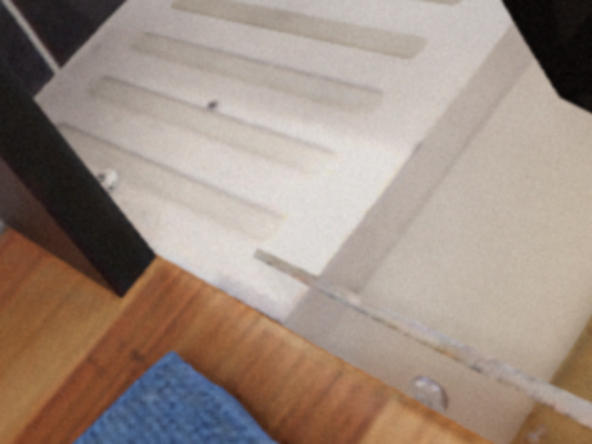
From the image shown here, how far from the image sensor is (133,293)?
0.193 metres

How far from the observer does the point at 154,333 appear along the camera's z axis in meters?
0.184

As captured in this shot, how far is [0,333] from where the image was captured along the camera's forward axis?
20.0 centimetres

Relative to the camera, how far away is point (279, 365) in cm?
16.9

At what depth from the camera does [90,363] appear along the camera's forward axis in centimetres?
18.5

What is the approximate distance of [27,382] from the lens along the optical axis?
18.8cm

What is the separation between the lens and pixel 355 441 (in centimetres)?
15.5

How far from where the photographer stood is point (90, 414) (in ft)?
0.581
